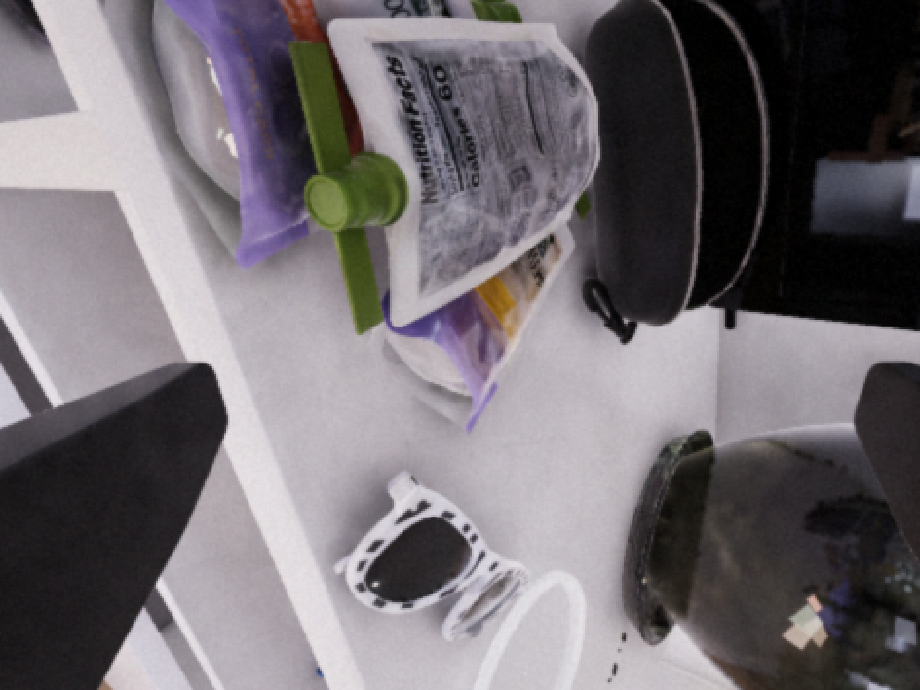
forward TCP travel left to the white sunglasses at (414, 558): 7.2 cm
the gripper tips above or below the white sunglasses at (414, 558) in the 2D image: above
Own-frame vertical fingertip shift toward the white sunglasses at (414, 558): down
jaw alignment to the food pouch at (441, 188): left 2.5 cm, then up 0.7 cm
